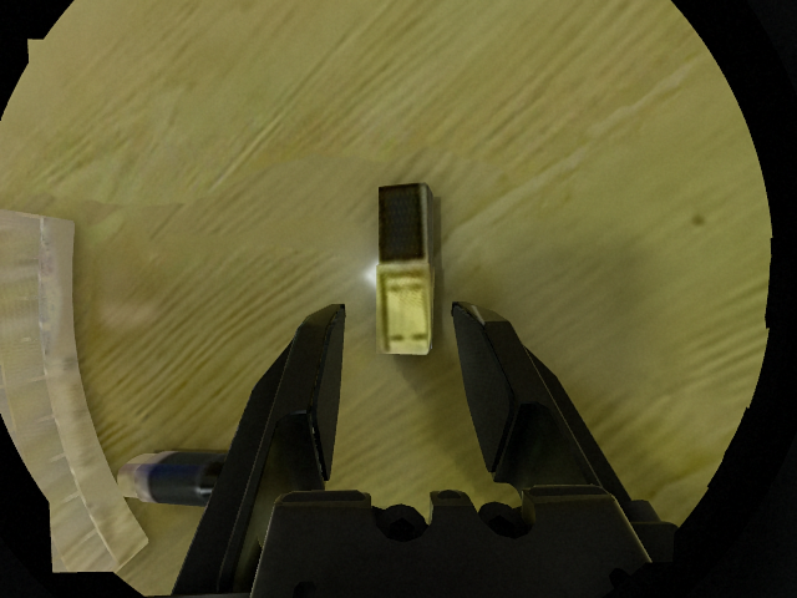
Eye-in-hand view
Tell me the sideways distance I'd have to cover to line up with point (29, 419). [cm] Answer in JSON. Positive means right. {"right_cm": -20.4}
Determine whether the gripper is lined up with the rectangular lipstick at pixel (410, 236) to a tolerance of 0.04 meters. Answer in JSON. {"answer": true}
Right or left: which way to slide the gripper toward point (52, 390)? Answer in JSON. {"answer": "left"}
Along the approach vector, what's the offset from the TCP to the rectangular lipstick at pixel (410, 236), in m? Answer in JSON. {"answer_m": 0.027}
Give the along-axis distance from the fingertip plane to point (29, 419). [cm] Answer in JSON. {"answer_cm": 2.8}
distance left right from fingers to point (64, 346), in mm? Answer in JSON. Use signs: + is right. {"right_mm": -189}
